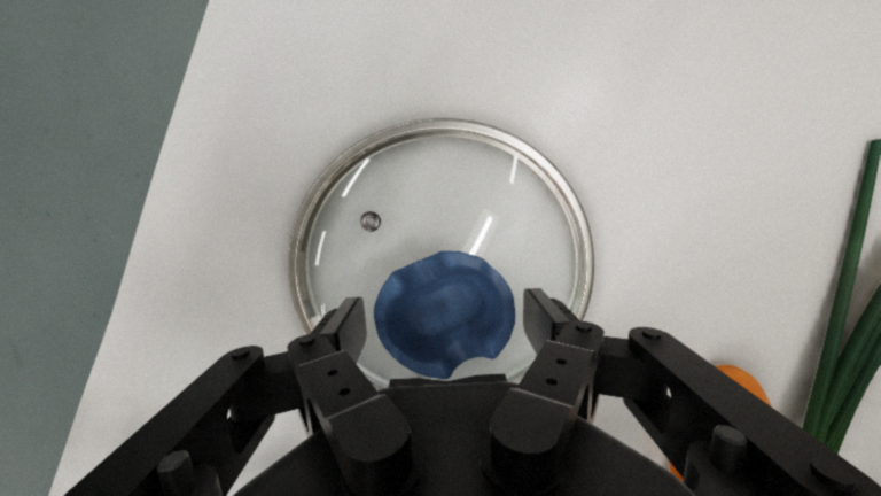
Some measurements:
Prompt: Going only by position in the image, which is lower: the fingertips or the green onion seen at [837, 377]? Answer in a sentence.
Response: In the image, the green onion seen at [837, 377] appears lower than the fingertips.

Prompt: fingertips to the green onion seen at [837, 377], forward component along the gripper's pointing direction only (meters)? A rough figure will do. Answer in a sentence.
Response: Ignoring sideways offset, the green onion seen at [837, 377] is ahead of the fingertips along the tool axis by 0.03 meters.

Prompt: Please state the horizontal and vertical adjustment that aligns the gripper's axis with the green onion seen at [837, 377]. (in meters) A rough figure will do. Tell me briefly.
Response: It's 0.24 meters to the right and 0.06 meters down.

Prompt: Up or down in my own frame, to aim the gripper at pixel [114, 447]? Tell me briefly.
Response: You'd move down.

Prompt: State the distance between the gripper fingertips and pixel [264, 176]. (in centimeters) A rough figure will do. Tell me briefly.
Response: Pixel [264, 176] lies roughly 12 centimeters from the fingertips.

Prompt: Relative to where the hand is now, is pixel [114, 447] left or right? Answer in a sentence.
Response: From the hand's current position, pixel [114, 447] is to the left.

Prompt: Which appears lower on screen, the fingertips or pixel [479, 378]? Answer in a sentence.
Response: Pixel [479, 378] is lower in the picture.

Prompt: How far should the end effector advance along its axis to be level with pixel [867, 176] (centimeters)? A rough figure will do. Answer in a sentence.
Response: The fingertips would come level with pixel [867, 176] after a forward move of 4 centimeters.

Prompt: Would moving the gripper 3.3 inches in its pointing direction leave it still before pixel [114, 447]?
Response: no

